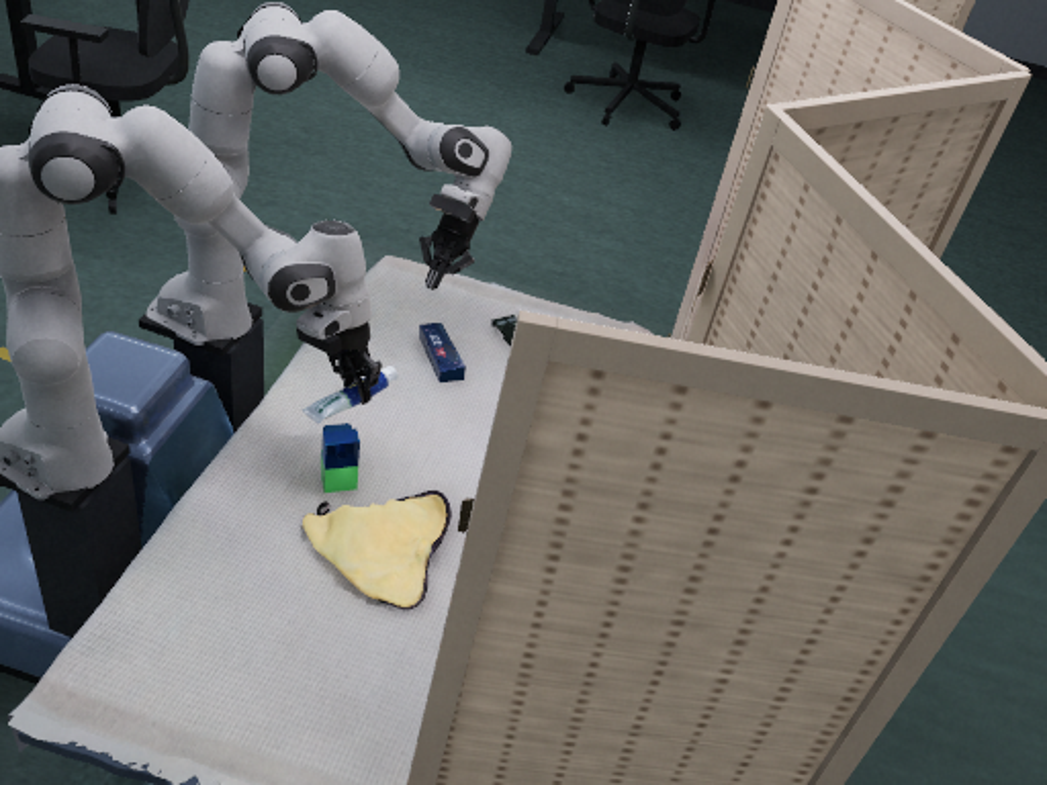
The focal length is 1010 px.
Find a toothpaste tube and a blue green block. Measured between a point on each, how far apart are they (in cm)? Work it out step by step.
Toothpaste tube: pixel (340, 399), depth ≈ 183.4 cm
Blue green block: pixel (344, 438), depth ≈ 185.0 cm
Gap in the image plane ≈ 7.1 cm
Depth gap = 185.0 - 183.4 = 1.6 cm
Straight-line distance = √(gap in the image plane² + depth gap²) = √(7.1² + 1.6²) = 7.3 cm
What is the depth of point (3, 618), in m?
2.118
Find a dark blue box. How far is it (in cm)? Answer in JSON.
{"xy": [446, 360], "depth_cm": 221.0}
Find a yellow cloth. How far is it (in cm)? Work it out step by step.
Position in the image: (391, 550)
Edge pixels: (374, 505), (384, 602)
Apparent span = √((384 - 374)² + (602 - 505)²) = 98 px
Real span ≈ 17.5 cm
Depth = focal length · real span / apparent span = 1010 · 17.5 / 98 = 180.4 cm
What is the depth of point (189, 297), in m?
2.133
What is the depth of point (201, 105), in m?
1.851
